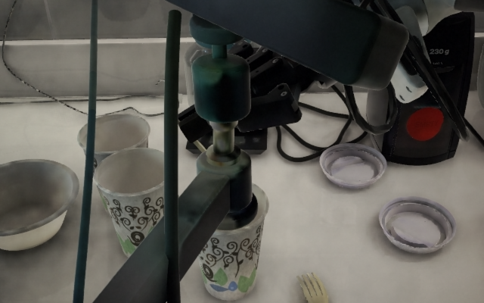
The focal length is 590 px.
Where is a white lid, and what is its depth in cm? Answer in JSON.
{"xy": [416, 217], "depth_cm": 75.0}
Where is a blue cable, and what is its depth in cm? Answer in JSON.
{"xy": [85, 207], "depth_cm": 55.7}
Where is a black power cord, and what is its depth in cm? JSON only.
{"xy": [321, 149], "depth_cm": 87.0}
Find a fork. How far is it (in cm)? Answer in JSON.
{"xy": [316, 299], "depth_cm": 63.1}
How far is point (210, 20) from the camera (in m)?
0.284
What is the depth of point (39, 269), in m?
0.696
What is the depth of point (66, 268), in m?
0.695
